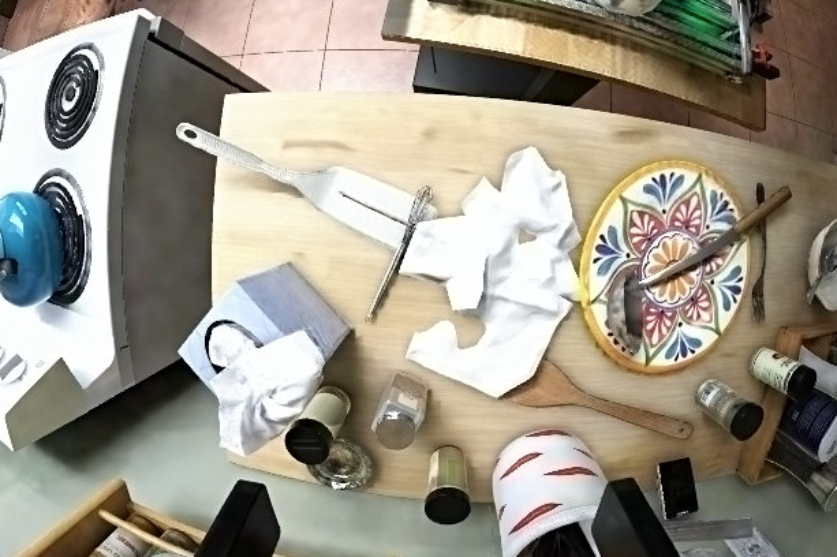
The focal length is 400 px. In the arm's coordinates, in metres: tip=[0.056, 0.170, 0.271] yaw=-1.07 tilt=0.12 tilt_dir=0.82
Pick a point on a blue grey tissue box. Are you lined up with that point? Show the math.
Blue grey tissue box: pixel (266, 388)
Spot straight below the gripper: (443, 277)
Error right in the picture ≈ -0.155 m
Error up in the picture ≈ -0.083 m
Picture right, in the arm's axes = (cos(yaw), sin(yaw)) = (cos(-1.07), sin(-1.07)) = (0.480, -0.877)
Picture up, in the arm's axes = (-sin(yaw), cos(yaw)) = (0.877, 0.480)
Move = error right × picture right + error up × picture up = -0.155 × (0.480, -0.877) + (-0.083) × (0.877, 0.480) = (-0.147, 0.096) m
Goal = tip + move = (0.056, 0.170) + (-0.147, 0.096) = (-0.091, 0.266) m
Length of the move = √((-0.147)² + 0.096²) = 0.176 m
Lined up (within 0.02 m)? 0.176 ≥ 0.02, so no
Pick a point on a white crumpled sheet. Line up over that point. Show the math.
White crumpled sheet: pixel (509, 272)
Spot straight below the gripper: (443, 277)
Error right in the picture ≈ 0.074 m
Error up in the picture ≈ 0.004 m
Picture right, in the arm's axes = (cos(yaw), sin(yaw)) = (cos(-1.07), sin(-1.07)) = (0.480, -0.877)
Picture up, in the arm's axes = (-sin(yaw), cos(yaw)) = (0.877, 0.480)
Move = error right × picture right + error up × picture up = 0.074 × (0.480, -0.877) + 0.004 × (0.877, 0.480) = (0.039, -0.063) m
Goal = tip + move = (0.056, 0.170) + (0.039, -0.063) = (0.095, 0.107) m
Length of the move = √(0.039² + (-0.063)²) = 0.074 m
Already lined up (within 0.02 m)? 0.074 ≥ 0.02, so no
